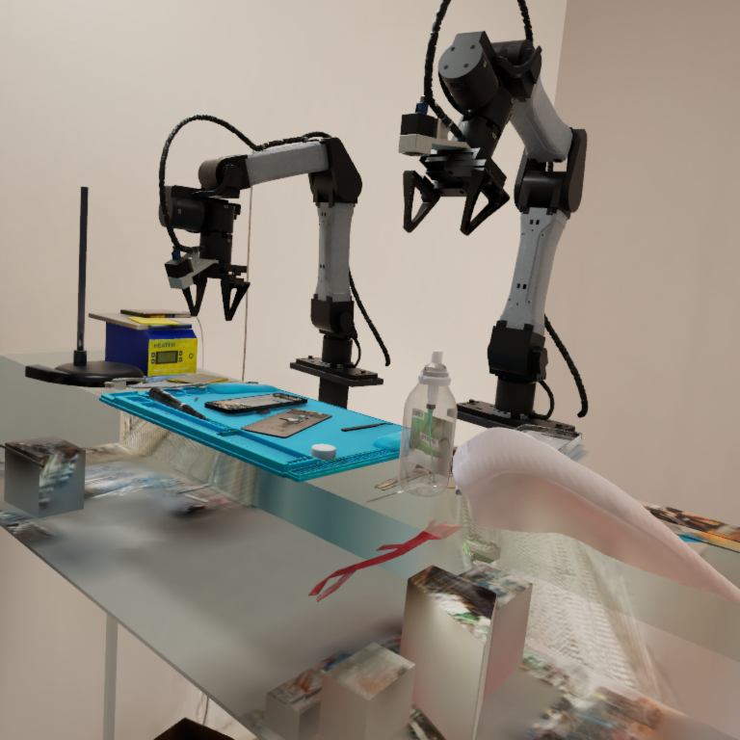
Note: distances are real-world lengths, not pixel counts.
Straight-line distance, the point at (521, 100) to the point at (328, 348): 666 millimetres.
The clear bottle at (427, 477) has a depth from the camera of 793 millimetres.
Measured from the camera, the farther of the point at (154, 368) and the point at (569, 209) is the point at (154, 368).
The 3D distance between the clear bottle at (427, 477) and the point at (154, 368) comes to 725 millimetres.
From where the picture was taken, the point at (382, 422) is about 1118 millimetres away.
